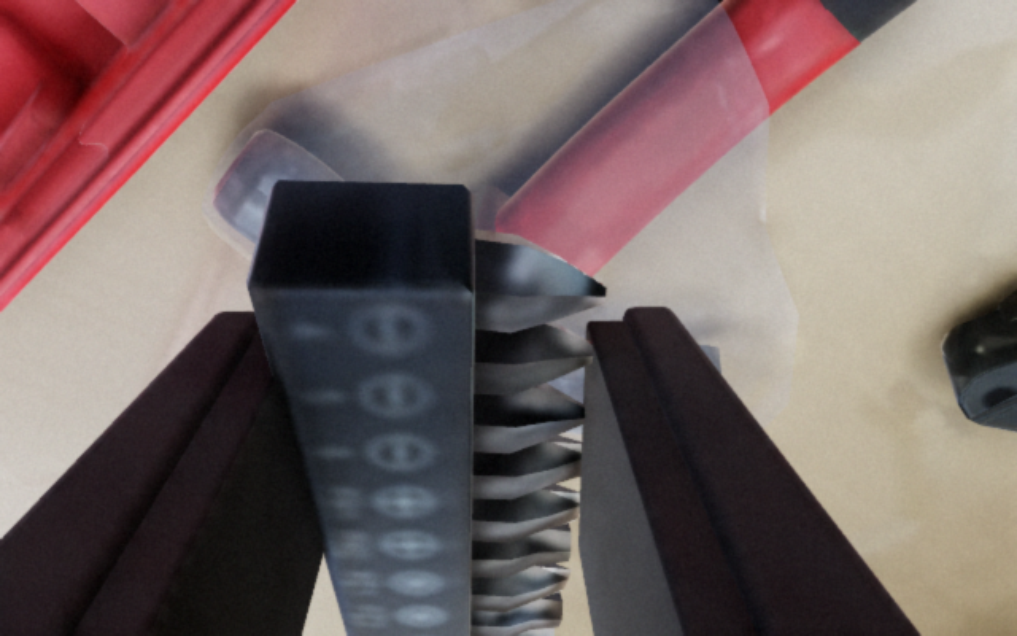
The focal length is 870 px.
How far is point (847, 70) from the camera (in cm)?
14.6
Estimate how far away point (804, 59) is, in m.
0.128
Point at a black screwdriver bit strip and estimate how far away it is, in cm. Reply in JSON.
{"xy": [452, 431], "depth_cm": 6.5}
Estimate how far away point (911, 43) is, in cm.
14.2
